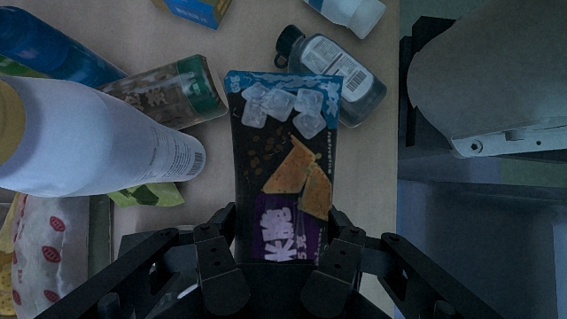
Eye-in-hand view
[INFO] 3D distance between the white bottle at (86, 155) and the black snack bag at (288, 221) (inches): 4.4
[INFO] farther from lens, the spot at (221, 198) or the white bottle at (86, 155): spot at (221, 198)
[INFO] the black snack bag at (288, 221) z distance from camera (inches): 4.8
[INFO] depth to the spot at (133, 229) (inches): 9.2
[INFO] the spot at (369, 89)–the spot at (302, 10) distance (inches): 6.0
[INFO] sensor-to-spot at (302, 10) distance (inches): 10.3
